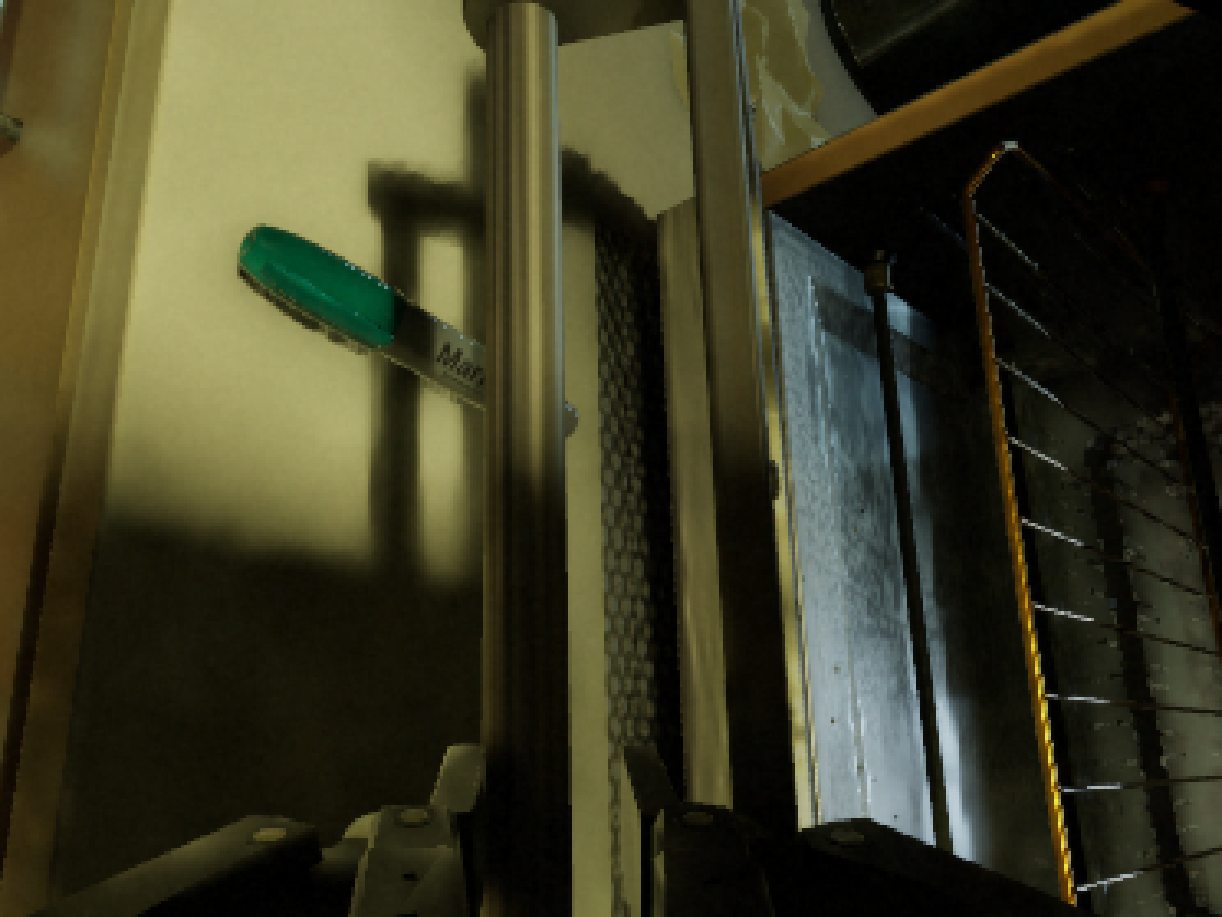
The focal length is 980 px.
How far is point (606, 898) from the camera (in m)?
0.343
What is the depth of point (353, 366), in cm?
31.5
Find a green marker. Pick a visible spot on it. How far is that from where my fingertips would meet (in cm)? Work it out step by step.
Where the fingertips would meet: at (550, 799), depth ≈ 17.8 cm
Green marker: at (349, 313), depth ≈ 29.4 cm
Forward = object depth - fingertip depth = 29.4 - 17.8 = 11.6 cm
Right of the fingertips ≈ -5.8 cm
Down from the fingertips ≈ -10.7 cm
Total distance = sqrt(forward^2 + right^2 + down^2) = sqrt(11.6^2 + (-5.8)^2 + (-10.7)^2) = 16.8 cm
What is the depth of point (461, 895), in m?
0.101
